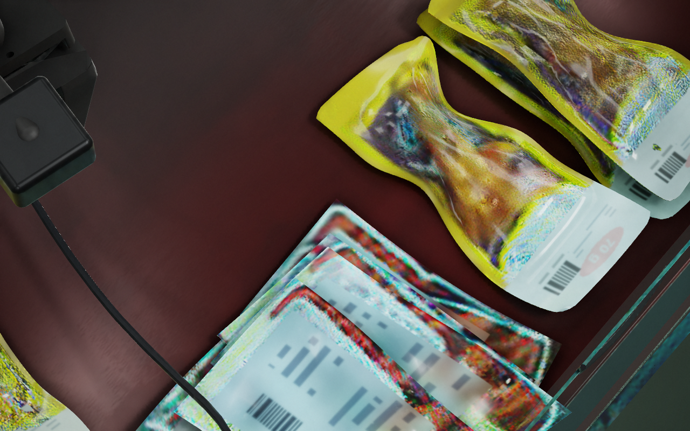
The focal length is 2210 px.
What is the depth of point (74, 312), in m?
1.148
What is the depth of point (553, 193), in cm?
115.8
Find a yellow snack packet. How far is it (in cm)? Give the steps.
Location: (389, 107)
Opposite edges: (354, 76), (605, 273)
Apparent span = √((605 - 354)² + (273 - 76)²) = 319 px
Physical span ≈ 17.2 cm
Depth = focal length · physical span / apparent span = 2210 · 17.2 / 319 = 119.2 cm
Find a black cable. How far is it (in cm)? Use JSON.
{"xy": [94, 290], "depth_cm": 110.9}
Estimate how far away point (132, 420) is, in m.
1.132
